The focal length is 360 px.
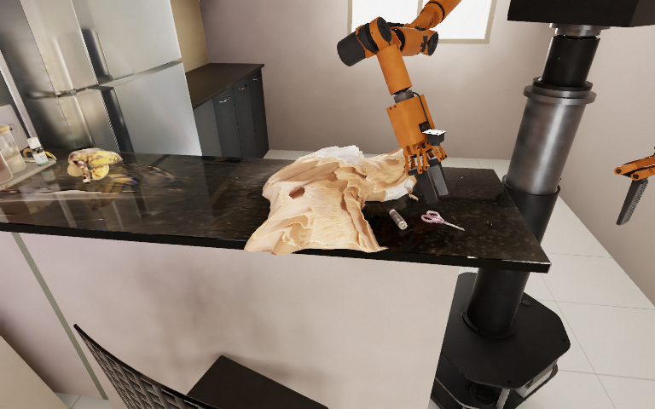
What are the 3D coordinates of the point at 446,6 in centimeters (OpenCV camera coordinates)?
(32.2, -53.7, 97.3)

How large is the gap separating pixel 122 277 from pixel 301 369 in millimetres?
624

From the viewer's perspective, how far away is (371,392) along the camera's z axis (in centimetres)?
118.6

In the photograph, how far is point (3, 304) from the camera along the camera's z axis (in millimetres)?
1289

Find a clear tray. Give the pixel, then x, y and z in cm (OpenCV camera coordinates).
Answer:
(25,174), at (-77.3, -7.7, 91.9)

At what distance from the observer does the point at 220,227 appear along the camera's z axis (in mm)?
719

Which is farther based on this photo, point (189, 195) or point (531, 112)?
point (531, 112)

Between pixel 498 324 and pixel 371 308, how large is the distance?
0.575 meters

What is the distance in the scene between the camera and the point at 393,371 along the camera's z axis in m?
1.118

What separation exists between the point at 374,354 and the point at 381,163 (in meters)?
0.594

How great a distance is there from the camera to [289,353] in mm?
1139

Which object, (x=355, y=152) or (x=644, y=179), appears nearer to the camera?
(x=644, y=179)

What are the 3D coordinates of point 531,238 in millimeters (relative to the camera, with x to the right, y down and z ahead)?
(387, 64, 681)

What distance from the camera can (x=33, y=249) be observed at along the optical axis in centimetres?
105.4

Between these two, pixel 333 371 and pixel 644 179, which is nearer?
pixel 644 179

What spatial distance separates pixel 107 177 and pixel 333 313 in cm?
70.1

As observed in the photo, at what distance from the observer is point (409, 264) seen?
35.41 inches

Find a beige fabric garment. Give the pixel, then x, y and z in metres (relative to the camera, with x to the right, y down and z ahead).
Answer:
(324, 181), at (-0.006, -0.048, 0.771)

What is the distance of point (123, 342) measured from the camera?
4.031ft
